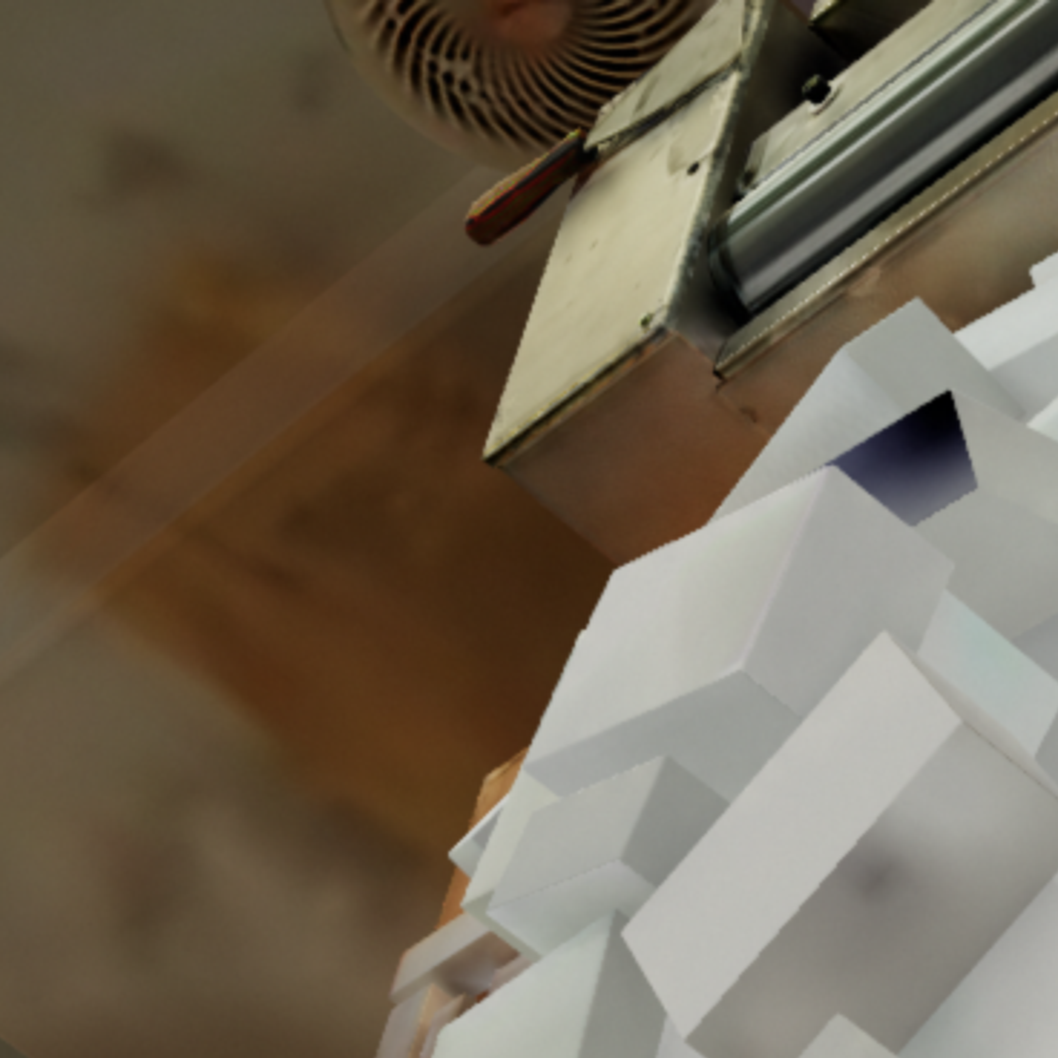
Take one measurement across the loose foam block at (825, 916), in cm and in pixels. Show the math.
Physical span ≈ 12.1 cm
Edge pixels: (702, 1057), (995, 722)
Apparent span = √((995 - 702)² + (1057 - 722)²) = 445 px
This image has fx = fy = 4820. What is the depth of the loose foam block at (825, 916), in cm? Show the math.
Depth = focal length · physical span / apparent span = 4820 · 12.1 / 445 = 131.1 cm
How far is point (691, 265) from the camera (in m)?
2.33
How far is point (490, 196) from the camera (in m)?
2.55
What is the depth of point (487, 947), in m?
2.30
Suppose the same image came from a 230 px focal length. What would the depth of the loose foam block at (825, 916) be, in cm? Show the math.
Depth = focal length · physical span / apparent span = 230 · 12.1 / 445 = 6.3 cm
